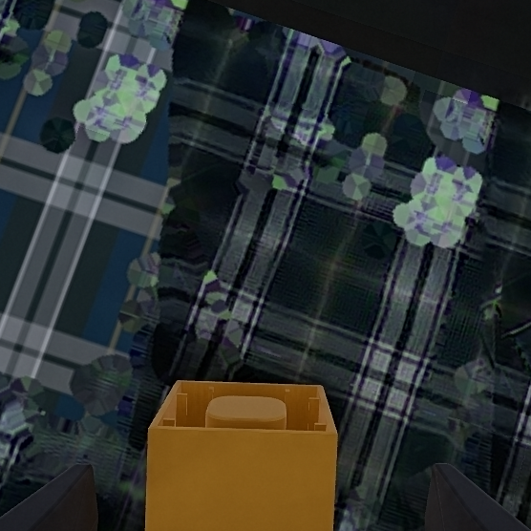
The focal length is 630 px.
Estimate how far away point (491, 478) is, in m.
0.14
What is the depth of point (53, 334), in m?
0.14
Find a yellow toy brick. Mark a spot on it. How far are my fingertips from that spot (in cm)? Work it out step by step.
Where the fingertips would meet: pixel (261, 493), depth ≈ 11.1 cm
Yellow toy brick: pixel (237, 439), depth ≈ 10.3 cm
Forward = object depth − fingertip depth = 10.3 − 11.1 = -0.8 cm
Right of the fingertips ≈ -0.4 cm
Down from the fingertips ≈ -1.1 cm
Distance = √(forward² + right² + down²) = √((-0.8)² + (-0.4)² + (-1.1)²) = 1.4 cm
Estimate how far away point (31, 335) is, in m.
0.14
